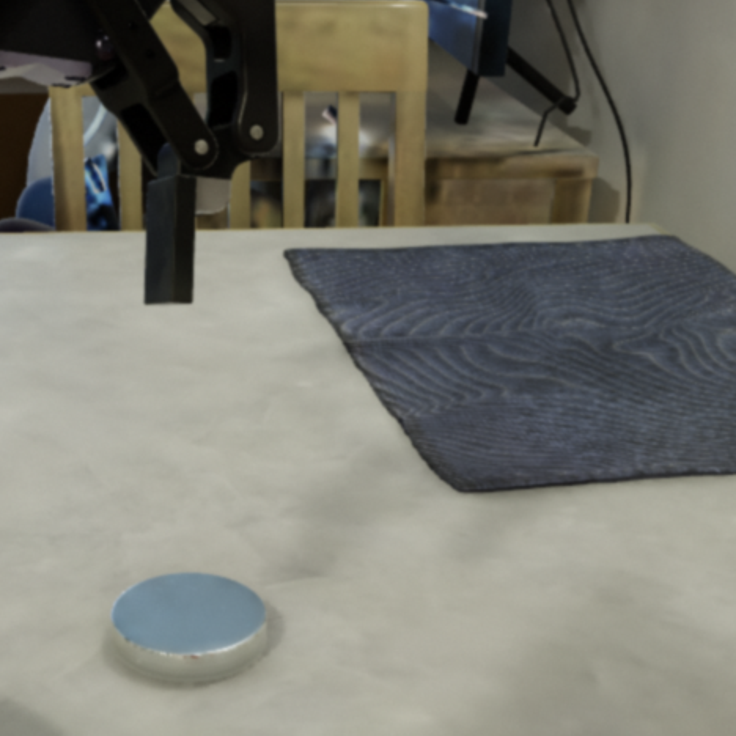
> In this picture, how far from the camera is the point at [515, 411]?
A: 54 centimetres B: 77 centimetres C: 111 centimetres D: 159 centimetres
B
> I want the one farther from the camera, the wooden chair at [364, 29] or the point at [214, 285].
A: the wooden chair at [364, 29] B: the point at [214, 285]
A
> What's the depth of the silver lid at [178, 631] in this frame?
A: 52 centimetres B: 79 centimetres
A
> how far behind the point at [568, 699], depth-wise, is the point at [442, 321]?
A: 40 centimetres B: 24 centimetres
A
> Tell me how far into the scene the dark blue placemat at [686, 327] sits, measured from the camera.
A: 45 centimetres B: 92 centimetres C: 22 centimetres D: 11 centimetres
B
> How far does the point at [233, 57] lie from the point of view of this shot?
A: 22 centimetres B: 40 centimetres
B
> how far apart the wooden chair at [364, 29] and the dark blue placemat at [686, 327]
A: 112 centimetres B: 67 centimetres C: 41 centimetres D: 185 centimetres
B
> Can you tell how far the point at [373, 537] is from the camera?
A: 42 centimetres B: 94 centimetres C: 142 centimetres D: 63 centimetres
D
